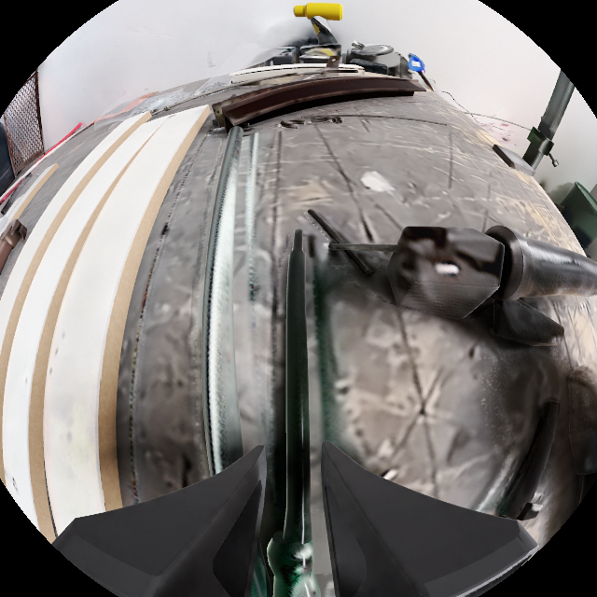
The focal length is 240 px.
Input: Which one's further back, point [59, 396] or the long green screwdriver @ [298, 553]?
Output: point [59, 396]
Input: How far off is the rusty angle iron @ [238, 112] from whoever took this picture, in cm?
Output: roughly 20.3cm
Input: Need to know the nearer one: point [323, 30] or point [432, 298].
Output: point [432, 298]
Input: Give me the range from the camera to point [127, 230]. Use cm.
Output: roughly 13.8cm
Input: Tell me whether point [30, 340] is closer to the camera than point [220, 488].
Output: no
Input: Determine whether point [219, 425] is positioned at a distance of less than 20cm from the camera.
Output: yes
